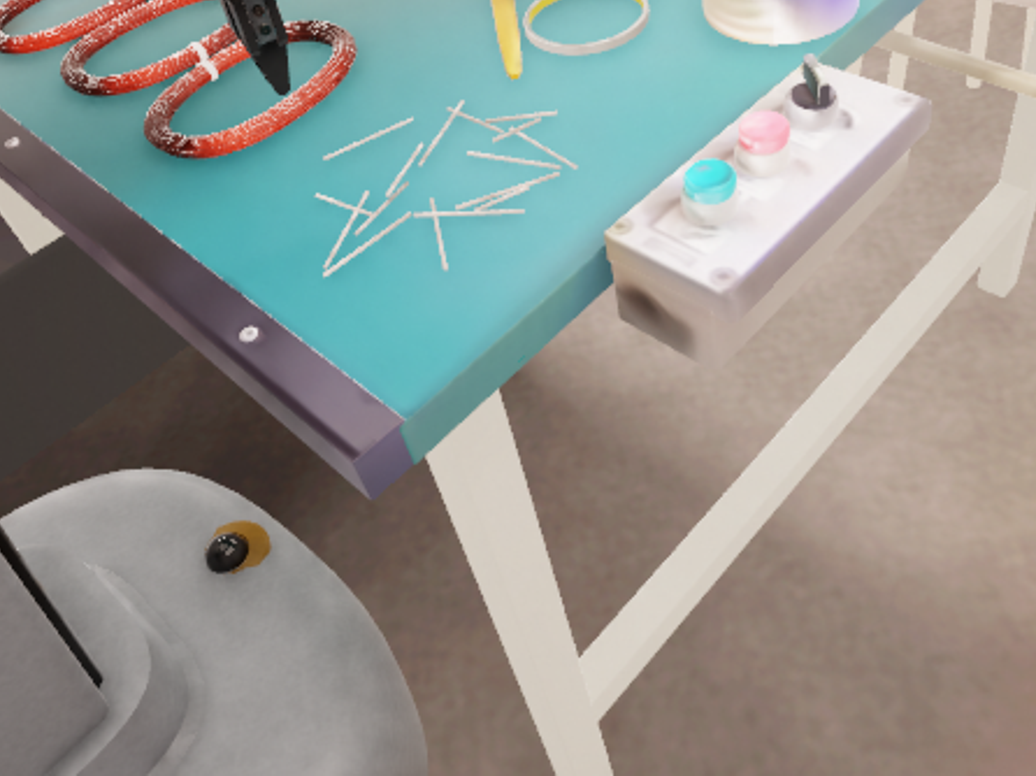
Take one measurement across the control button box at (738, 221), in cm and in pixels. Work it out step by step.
Actual size ≈ 18.5 cm
Edges: (636, 328), (875, 81)
Size in pixels = √((875 - 636)² + (328 - 81)²) = 344 px
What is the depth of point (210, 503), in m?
0.98
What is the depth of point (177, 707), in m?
0.80
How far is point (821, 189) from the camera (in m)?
0.46
